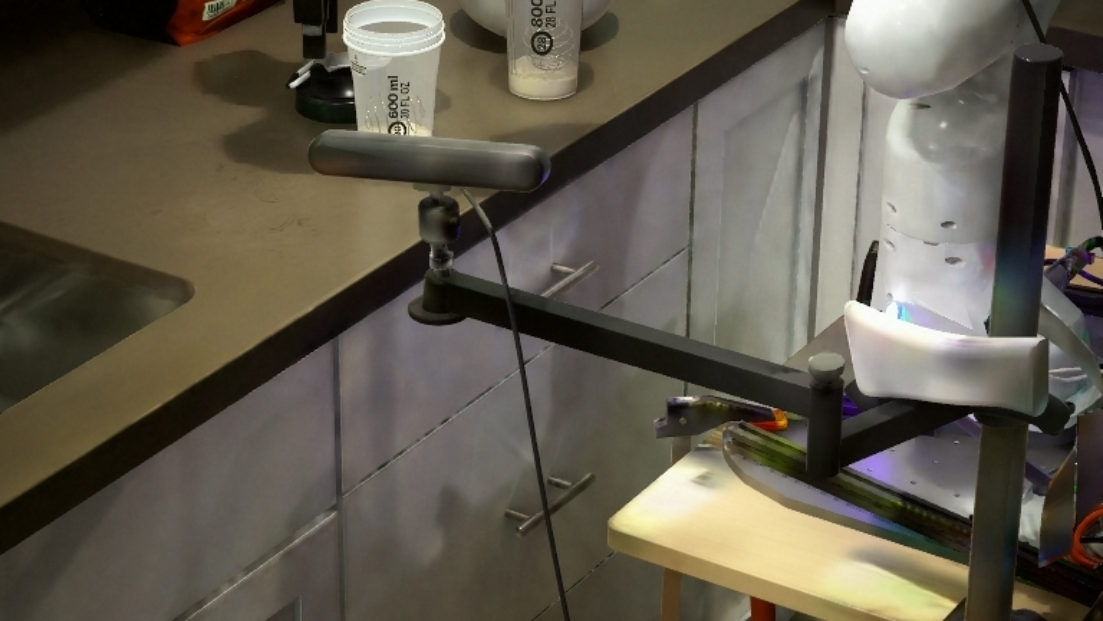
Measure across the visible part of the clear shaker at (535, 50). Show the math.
Physical size ≈ 6.9 cm
Edge pixels: (507, 50), (579, 50)
Apparent size = 579 - 507 = 72 px
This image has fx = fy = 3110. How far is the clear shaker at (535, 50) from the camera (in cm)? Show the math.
Distance from the camera = focal length · physical size / apparent size = 3110 · 6.9 / 72 = 298.0 cm
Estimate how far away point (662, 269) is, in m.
3.134
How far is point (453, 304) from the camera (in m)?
2.287
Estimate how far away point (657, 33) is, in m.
3.136
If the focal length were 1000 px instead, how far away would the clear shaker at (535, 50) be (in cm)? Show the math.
Distance from the camera = focal length · physical size / apparent size = 1000 · 6.9 / 72 = 95.8 cm
